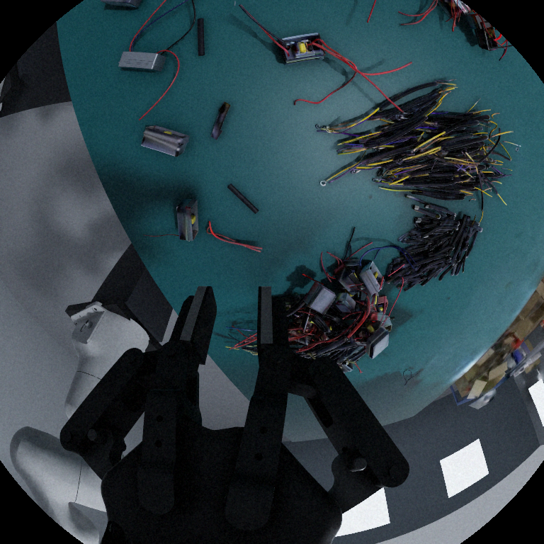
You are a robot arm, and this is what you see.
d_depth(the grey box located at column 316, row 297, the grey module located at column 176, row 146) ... 4.0 inches
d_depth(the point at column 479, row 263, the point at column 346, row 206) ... 2.6 inches
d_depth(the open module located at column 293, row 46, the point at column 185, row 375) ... 2.7 inches
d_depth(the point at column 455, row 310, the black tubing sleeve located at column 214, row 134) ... 9.0 inches
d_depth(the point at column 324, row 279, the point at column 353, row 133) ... 5.5 inches
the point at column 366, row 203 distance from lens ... 10.6 inches
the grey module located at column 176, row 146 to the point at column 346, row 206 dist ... 8.3 inches
